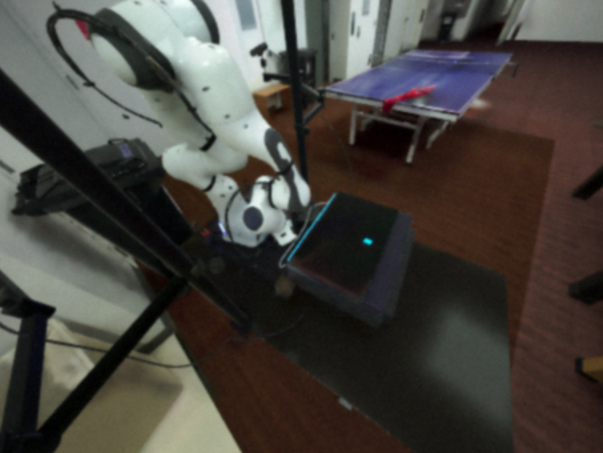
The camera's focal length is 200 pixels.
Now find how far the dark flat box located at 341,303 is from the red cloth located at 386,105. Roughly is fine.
approx. 86 inches

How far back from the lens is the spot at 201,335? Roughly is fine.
approx. 58 inches

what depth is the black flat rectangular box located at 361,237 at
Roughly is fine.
approx. 25 inches

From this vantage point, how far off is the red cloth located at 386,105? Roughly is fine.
approx. 77 inches

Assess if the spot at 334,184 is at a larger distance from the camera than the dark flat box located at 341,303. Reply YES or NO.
YES

